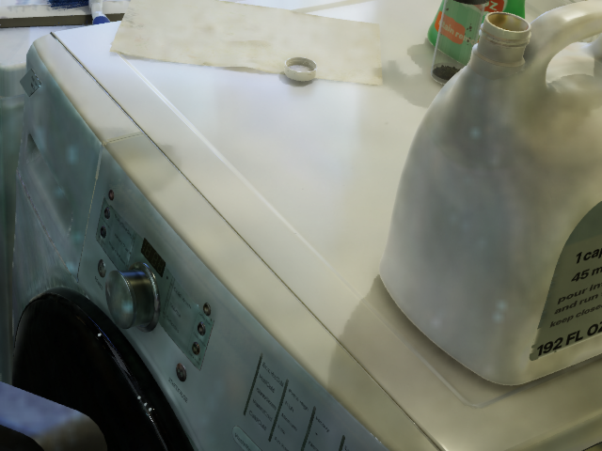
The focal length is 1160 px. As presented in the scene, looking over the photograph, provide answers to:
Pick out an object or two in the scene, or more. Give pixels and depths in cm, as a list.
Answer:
- washing machine knob (132, 297): 96.3 cm
- small white screw cap (302, 68): 119.3 cm
- white cloth (245, 26): 126.2 cm

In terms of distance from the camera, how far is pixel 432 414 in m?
0.802

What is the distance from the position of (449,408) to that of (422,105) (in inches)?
17.13

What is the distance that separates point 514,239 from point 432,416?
5.38 inches

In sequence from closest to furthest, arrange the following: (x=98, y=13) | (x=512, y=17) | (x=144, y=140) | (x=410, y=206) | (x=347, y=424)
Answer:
(x=512, y=17) < (x=347, y=424) < (x=410, y=206) < (x=144, y=140) < (x=98, y=13)

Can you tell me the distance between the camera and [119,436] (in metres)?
1.017

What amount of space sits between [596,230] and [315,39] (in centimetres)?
55.1

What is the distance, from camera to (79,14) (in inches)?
55.74

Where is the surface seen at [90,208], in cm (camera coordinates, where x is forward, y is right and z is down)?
(107.3, -19.5, -1.6)

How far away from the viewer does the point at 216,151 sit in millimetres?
1051

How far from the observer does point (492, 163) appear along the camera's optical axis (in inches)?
30.00

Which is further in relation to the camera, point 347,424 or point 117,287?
point 117,287

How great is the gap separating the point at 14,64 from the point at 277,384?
629 mm

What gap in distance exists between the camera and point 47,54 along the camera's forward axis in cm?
116.0

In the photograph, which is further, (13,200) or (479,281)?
(13,200)

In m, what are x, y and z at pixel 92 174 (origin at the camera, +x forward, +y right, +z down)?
(1.063, -0.192, -0.047)

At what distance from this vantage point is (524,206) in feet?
2.493

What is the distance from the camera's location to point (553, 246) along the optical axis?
2.513 ft
